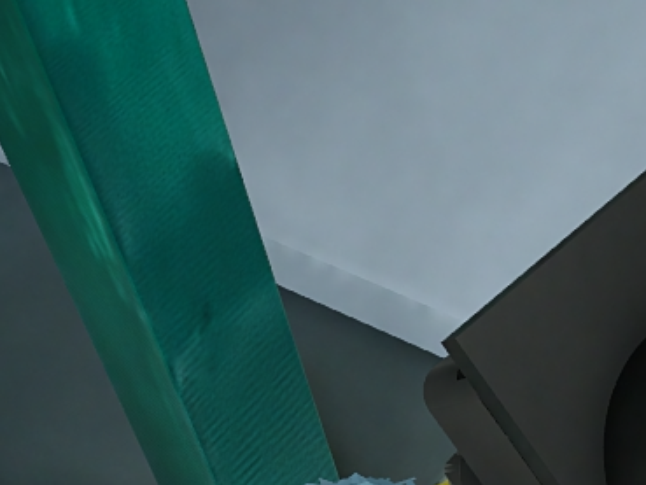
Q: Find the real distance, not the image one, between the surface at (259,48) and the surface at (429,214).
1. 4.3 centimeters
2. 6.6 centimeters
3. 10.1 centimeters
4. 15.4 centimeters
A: 4.
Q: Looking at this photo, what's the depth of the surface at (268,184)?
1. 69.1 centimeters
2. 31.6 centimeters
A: 1.
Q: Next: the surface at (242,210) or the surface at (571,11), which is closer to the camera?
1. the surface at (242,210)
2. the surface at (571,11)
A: 1.
